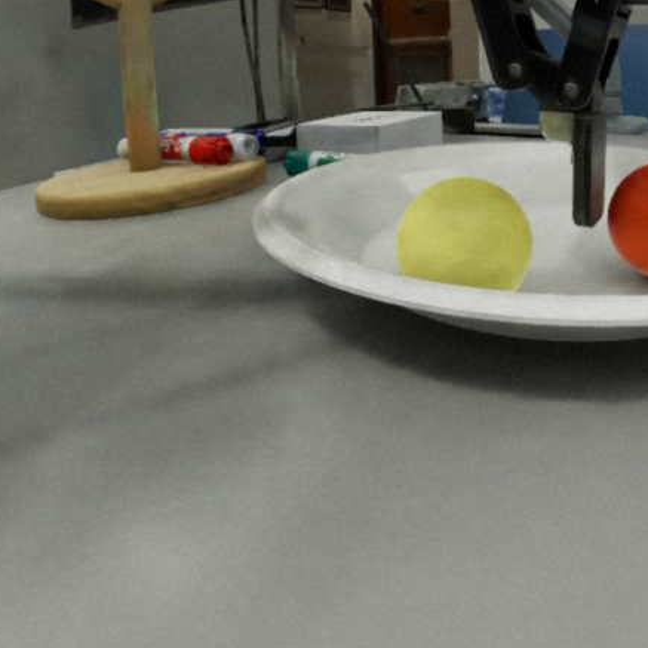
In terms of distance from the camera, by what margin does the spot at column 378, row 120 exceed the wooden stand seen at column 94, row 199?
[A] 2in
[B] 17in
[C] 4in
[D] 8in
C
In terms of distance from the camera, by what margin does the spot at column 620, row 126 exceed the spot at column 389, row 159?
[A] 5in
[B] 10in
B
In terms of distance from the camera, by what margin does the spot at column 636, row 57 exceed the spot at column 503, row 306?
[A] 31in
[B] 67in
A
In terms of distance from the camera, by what margin does the spot at column 183, row 97 exceed the spot at column 561, row 254?
[A] 60in
[B] 41in
B
Straight-line distance, the wooden stand seen at column 94, row 199 to the spot at column 620, row 126?
[A] 69in
[B] 37in
[C] 19in
C
